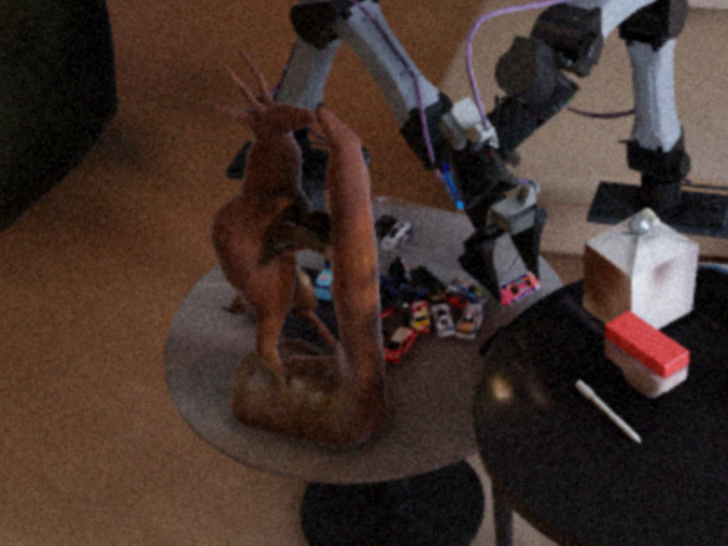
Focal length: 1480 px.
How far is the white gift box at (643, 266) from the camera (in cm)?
179.4
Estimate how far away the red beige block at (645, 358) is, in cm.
173.7
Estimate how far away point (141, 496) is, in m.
2.473
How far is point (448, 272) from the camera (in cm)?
225.7
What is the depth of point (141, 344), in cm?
277.8
